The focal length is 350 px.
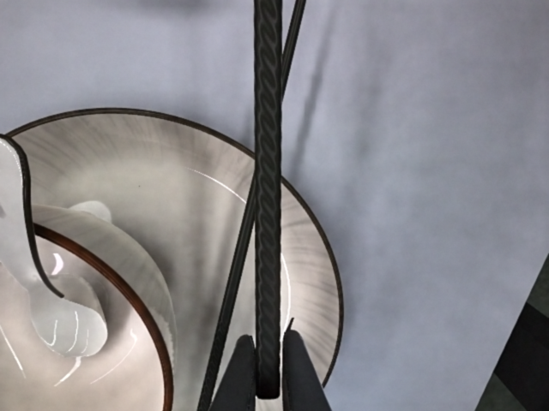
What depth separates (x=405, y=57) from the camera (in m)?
0.156

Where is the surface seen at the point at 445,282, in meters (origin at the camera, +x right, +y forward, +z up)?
(0.091, 0.185, -0.041)

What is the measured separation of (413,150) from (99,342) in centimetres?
17.4

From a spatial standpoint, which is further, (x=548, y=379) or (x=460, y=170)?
(x=548, y=379)

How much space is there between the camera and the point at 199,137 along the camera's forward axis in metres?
0.140

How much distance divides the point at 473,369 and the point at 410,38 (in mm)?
183

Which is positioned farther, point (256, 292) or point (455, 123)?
point (455, 123)

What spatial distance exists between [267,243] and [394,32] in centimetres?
12.6

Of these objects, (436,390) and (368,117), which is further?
(436,390)

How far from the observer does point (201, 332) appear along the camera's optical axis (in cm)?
18.3

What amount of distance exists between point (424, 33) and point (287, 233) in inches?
4.24

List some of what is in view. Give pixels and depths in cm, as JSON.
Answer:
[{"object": "black chopstick", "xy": [265, 89], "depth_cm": 6.9}, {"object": "white spoon", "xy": [65, 318], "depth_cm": 16.5}]

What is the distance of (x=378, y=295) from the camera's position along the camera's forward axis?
18.7 cm

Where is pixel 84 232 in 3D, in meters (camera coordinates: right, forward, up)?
(-0.061, 0.112, -0.009)

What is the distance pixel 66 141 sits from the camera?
0.474 feet

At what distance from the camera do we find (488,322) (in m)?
0.192

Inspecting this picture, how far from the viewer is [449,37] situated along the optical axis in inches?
6.07

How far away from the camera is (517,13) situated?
0.499 ft
